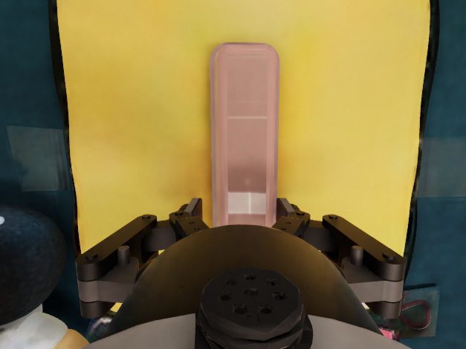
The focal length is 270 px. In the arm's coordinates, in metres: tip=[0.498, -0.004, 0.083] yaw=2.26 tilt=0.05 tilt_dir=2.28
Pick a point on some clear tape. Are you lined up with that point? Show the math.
Clear tape: at (452, 177)
Spot straight below the gripper: (238, 205)
Error right in the picture: about 0.190 m
Error up in the picture: about 0.021 m
Picture right, in the arm's axes = (cos(yaw), sin(yaw)) = (cos(2.26), sin(2.26)) = (-0.636, 0.772)
Picture up, in the arm's axes = (-sin(yaw), cos(yaw)) = (-0.772, -0.636)
Move = error right * picture right + error up * picture up = 0.190 * (-0.636, 0.772) + 0.021 * (-0.772, -0.636) = (-0.137, 0.133) m
Target = tip + move = (0.498, -0.004) + (-0.137, 0.133) = (0.361, 0.129) m
Distance to move = sqrt((-0.137)^2 + 0.133^2) = 0.191 m
Lined up (within 0.02 m)? 0.191 >= 0.02, so no
